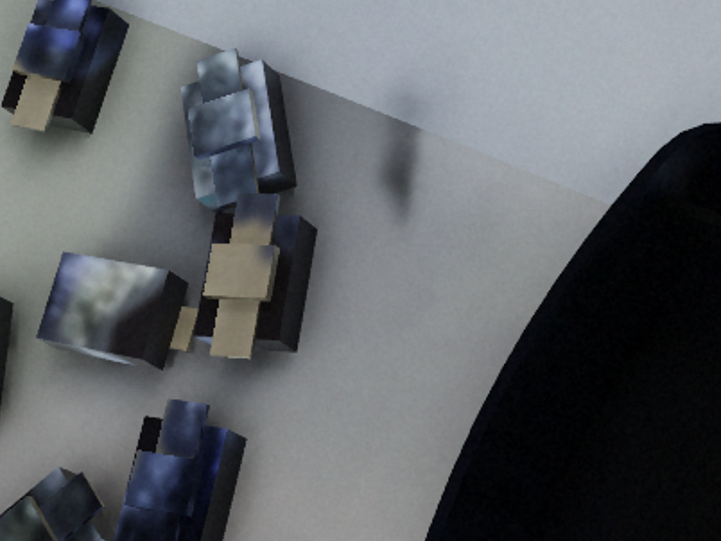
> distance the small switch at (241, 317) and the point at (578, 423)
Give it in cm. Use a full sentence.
The real-world distance between the small switch at (241, 317) and the point at (578, 423) is approximately 7.3 centimeters.
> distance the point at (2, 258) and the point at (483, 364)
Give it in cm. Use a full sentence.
The real-world distance between the point at (2, 258) and the point at (483, 364) is approximately 11.5 centimeters.
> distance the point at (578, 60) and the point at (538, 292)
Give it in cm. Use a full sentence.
The real-world distance between the point at (578, 60) and the point at (538, 292) is approximately 4.8 centimeters.
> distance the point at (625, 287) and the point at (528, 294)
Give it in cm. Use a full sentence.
The real-world distance between the point at (625, 287) and the point at (528, 294) is approximately 3.6 centimeters.
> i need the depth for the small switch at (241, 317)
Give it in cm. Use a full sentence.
From where the picture was taken, the small switch at (241, 317) is about 39.7 centimeters away.
